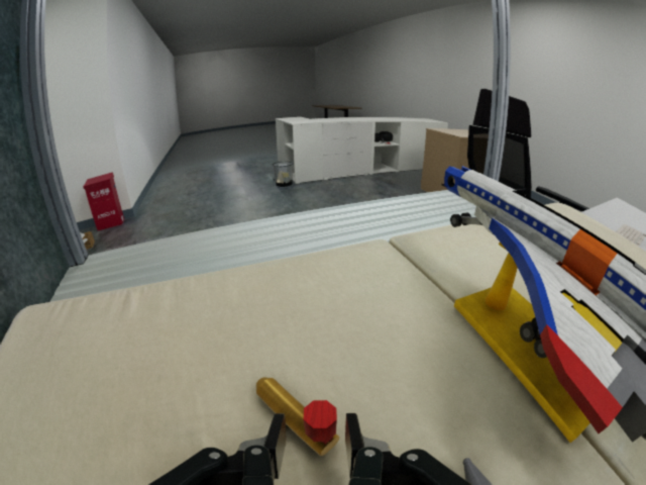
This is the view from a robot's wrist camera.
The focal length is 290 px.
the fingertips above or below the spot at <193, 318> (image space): below
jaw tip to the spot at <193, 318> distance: 20.2 centimetres
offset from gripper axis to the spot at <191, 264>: 22.4 centimetres left, then 8.4 centimetres up
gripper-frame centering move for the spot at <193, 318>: 13.9 centimetres left, then 3.0 centimetres up
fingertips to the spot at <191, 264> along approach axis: 31.5 centimetres
